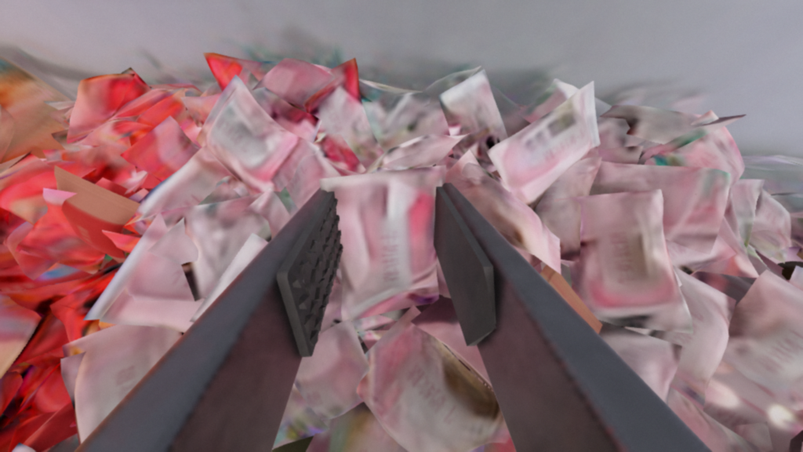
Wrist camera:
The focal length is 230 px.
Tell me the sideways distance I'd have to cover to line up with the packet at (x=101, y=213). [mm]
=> Left: 143 mm.
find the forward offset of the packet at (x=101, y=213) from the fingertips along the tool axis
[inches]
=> 1.2 in.
